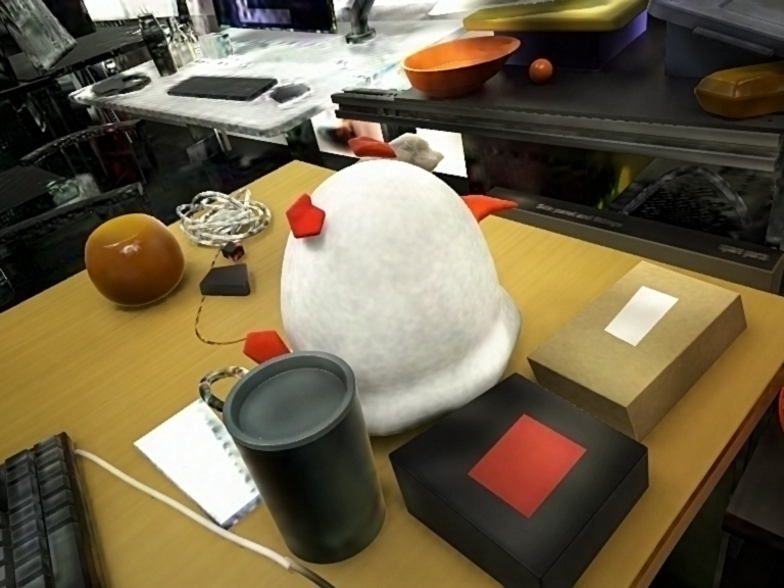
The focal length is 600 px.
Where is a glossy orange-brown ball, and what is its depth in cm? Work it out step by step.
Position in the image: (154, 259)
Endpoints: (92, 280), (176, 238)
Span in pixels = √((176 - 92)² + (280 - 238)²) = 94 px
Real span ≈ 10.5 cm
Depth = focal length × real span / span in pixels = 600 × 10.5 / 94 = 67.0 cm
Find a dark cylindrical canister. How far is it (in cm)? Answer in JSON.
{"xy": [313, 497], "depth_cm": 35.9}
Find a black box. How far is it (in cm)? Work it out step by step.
Position in the image: (559, 498)
Endpoints: (457, 551), (569, 403)
Span in pixels = √((569 - 457)² + (551 - 403)²) = 186 px
Real span ≈ 12.2 cm
Depth = focal length × real span / span in pixels = 600 × 12.2 / 186 = 39.4 cm
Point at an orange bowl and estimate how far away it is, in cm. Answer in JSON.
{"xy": [432, 61], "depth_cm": 101.6}
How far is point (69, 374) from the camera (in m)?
0.639
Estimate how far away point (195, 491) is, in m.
0.469
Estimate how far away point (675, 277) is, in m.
0.511
